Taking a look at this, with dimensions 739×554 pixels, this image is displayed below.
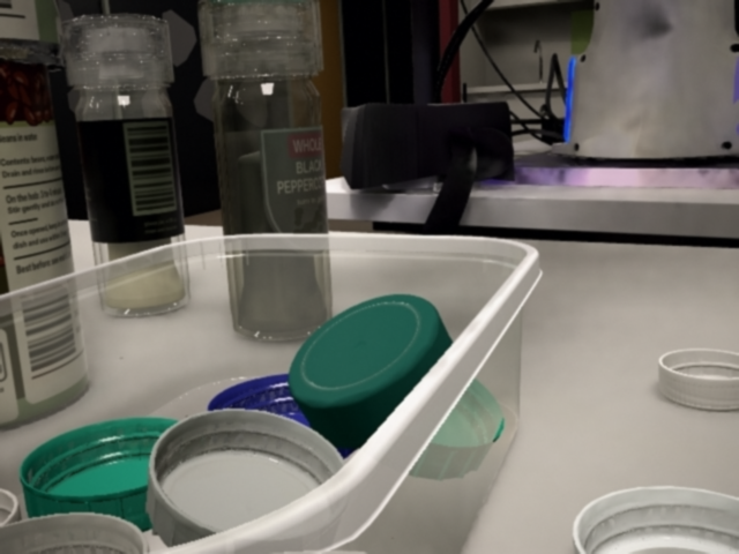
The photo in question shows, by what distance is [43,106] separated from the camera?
0.237 m

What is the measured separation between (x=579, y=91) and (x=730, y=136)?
131mm

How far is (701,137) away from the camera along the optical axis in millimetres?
611

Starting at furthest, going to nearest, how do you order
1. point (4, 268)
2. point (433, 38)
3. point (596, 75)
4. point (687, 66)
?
1. point (433, 38)
2. point (596, 75)
3. point (687, 66)
4. point (4, 268)

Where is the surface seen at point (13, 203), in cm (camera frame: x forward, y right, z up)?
(22.5, -10.5, 2.2)

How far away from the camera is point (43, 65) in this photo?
240 mm

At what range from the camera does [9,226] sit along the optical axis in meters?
0.225

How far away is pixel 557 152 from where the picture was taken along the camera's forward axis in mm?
710

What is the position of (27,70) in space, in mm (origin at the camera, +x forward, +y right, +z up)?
(229, -102, 61)

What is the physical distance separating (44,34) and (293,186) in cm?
10.1

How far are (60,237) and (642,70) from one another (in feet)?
1.680

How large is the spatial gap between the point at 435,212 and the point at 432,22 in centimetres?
41.4

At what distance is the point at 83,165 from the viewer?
348mm

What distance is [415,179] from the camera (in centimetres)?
62.8

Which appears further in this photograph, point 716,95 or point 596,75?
point 596,75

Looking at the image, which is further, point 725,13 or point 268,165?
point 725,13

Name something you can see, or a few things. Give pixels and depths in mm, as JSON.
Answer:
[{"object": "black box", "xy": [431, 151], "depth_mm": 624}, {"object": "clear shaker", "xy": [126, 193], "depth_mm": 342}]

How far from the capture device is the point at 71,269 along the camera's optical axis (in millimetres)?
254
